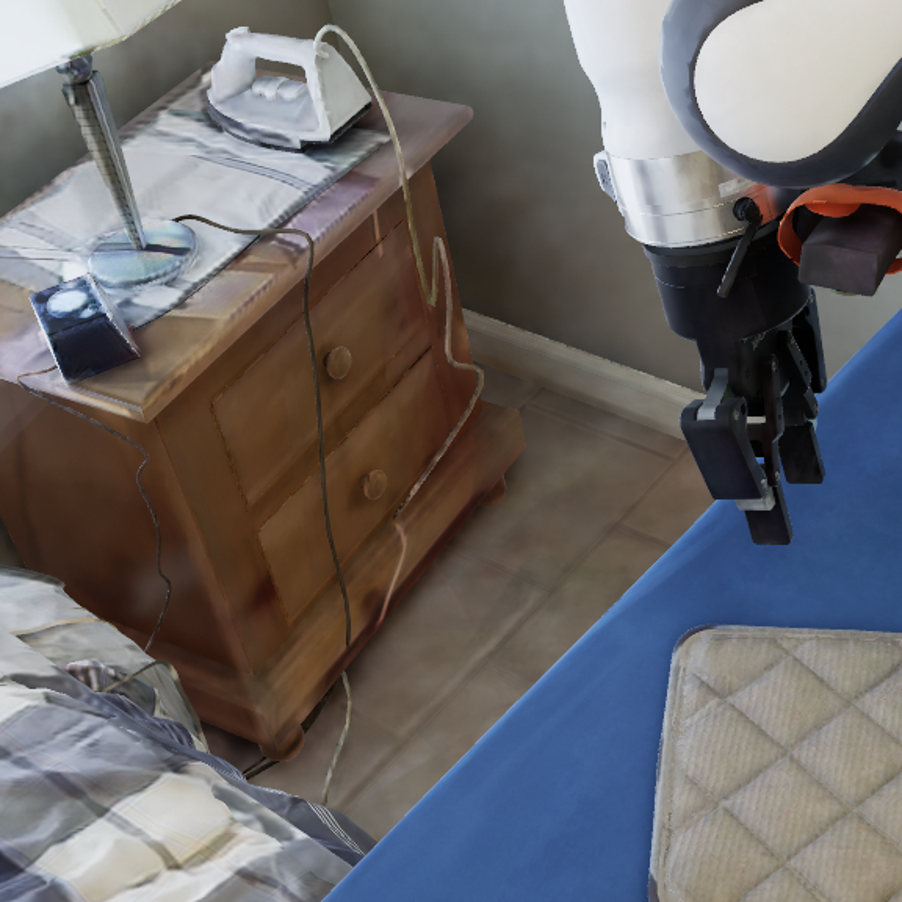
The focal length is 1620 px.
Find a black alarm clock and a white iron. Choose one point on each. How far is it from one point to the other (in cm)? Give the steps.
Black alarm clock: at (80, 331), depth: about 170.2 cm
White iron: at (235, 94), depth: about 208.2 cm
Difference in the image plane: about 34.3 cm
Depth difference = 208.2 - 170.2 = 38.0 cm
Straight-line distance = sqrt(difference in the image plane^2 + depth difference^2) = sqrt(34.3^2 + 38.0^2) = 51.2 cm
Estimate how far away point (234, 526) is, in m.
1.945
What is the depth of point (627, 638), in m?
1.040
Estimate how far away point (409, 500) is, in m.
2.223
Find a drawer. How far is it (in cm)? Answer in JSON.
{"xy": [373, 292], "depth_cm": 207.8}
